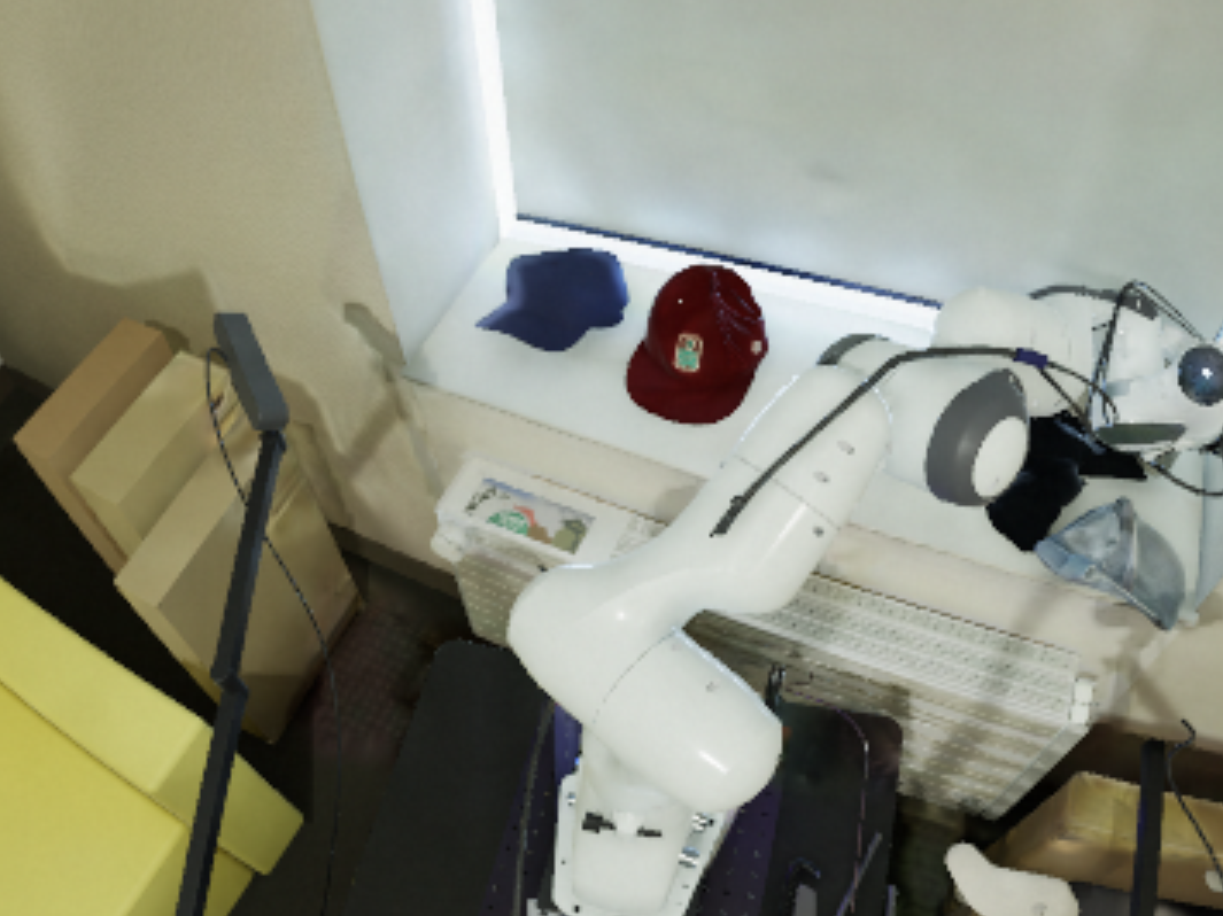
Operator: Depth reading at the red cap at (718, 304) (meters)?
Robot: Roughly 1.46 meters.
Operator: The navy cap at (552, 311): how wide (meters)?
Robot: Probably around 0.20 meters.
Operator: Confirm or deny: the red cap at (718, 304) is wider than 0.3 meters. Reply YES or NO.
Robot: NO
